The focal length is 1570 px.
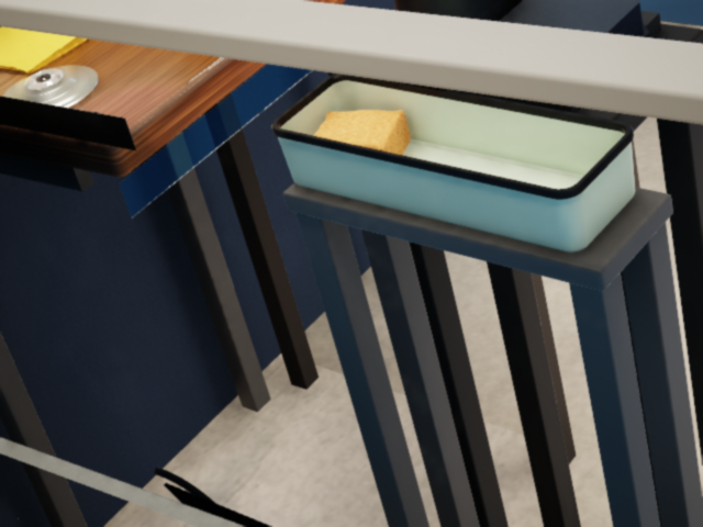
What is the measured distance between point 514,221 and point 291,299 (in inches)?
35.74

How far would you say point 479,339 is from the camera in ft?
6.888

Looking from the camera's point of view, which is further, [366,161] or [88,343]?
[88,343]

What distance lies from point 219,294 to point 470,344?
356 mm

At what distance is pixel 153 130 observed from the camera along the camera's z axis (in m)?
1.315

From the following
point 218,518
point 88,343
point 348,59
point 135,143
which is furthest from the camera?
point 88,343

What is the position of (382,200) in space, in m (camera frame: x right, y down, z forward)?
(0.025, -0.050, 1.230)

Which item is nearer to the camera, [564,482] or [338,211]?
[338,211]

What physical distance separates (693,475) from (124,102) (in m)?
0.576

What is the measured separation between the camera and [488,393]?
2.006 meters

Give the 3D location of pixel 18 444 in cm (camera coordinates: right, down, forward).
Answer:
(-36.3, 19.7, 170.6)

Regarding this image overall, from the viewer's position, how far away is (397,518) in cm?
148.9

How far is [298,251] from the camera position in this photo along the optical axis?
7.072 ft

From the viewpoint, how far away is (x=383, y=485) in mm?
1469

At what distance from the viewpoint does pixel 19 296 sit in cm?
177.7

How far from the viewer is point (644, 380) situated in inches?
49.46

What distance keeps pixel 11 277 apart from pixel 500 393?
25.11 inches
